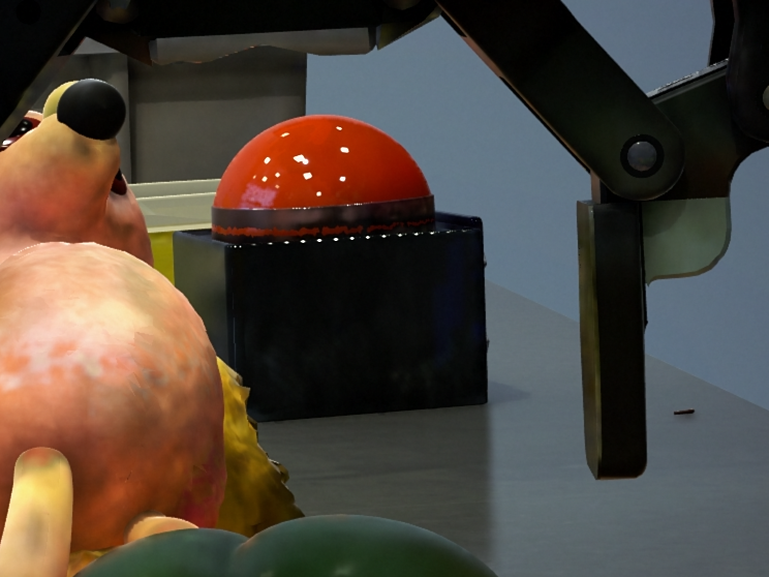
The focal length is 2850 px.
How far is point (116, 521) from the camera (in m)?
0.667
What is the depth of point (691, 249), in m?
0.383
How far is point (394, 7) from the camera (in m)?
0.381
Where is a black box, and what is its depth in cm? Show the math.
Pixel: (321, 252)
Edges: (173, 277), (484, 252)
Apparent size = √((484 − 173)² + (277 − 252)²) = 312 px
Real size ≈ 13.4 cm
Depth = focal length × real size ÷ apparent size = 2850 × 13.4 ÷ 312 = 122.4 cm
